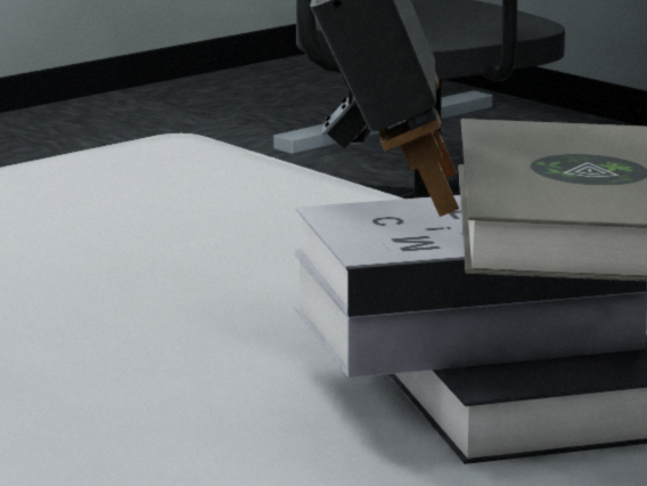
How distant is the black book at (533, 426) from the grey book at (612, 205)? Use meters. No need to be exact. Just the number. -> 0.2
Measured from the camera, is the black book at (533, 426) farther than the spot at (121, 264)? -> no
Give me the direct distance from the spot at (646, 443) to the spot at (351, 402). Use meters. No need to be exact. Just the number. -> 0.2
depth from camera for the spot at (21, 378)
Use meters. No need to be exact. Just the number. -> 1.6
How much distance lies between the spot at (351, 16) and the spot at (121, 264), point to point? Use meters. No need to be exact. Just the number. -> 0.6
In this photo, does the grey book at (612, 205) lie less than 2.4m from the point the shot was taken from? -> yes
